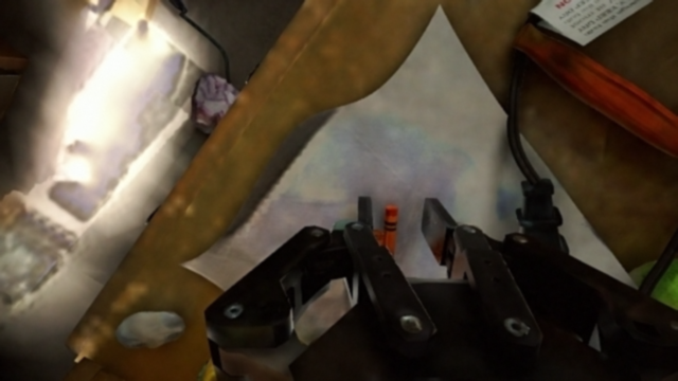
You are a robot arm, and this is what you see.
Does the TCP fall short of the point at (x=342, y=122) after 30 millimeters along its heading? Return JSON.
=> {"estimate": false}
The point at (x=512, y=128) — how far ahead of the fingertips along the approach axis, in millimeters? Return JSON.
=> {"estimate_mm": 6}
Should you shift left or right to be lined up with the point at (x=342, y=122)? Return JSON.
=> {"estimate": "left"}
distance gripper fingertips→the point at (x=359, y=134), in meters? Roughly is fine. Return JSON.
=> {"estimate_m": 0.05}
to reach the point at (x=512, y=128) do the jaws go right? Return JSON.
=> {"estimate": true}
